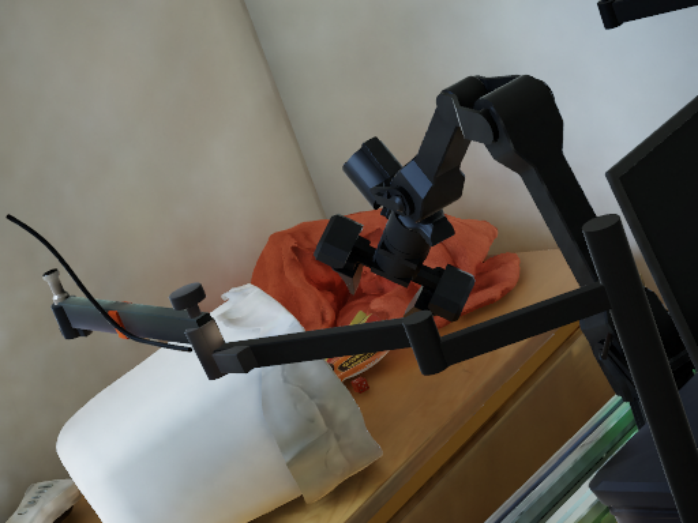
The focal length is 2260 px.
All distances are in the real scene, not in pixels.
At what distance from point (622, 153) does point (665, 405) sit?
1141mm

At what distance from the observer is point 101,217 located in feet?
9.619

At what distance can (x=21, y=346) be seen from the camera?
2.797 m

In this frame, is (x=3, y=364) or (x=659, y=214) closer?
(x=659, y=214)

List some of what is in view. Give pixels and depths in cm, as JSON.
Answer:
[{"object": "white bin liner", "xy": [331, 439], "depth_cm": 248.0}]

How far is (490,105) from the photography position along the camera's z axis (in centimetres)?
226.7

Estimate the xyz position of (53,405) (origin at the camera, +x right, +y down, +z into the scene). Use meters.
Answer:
(-0.370, 0.180, 2.833)

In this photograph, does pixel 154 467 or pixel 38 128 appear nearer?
pixel 154 467

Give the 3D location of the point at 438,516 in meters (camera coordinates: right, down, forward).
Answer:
(0.102, 0.291, 2.572)

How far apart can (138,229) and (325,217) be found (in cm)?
40.6

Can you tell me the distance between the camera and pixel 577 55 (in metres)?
2.924

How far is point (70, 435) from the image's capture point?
101.27 inches

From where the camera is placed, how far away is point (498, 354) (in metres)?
2.743

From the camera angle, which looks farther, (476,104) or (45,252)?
(45,252)

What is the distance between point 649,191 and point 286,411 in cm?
63.3

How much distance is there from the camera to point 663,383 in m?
1.845

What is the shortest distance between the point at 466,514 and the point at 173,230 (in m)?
0.658

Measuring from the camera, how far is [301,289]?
2.948m
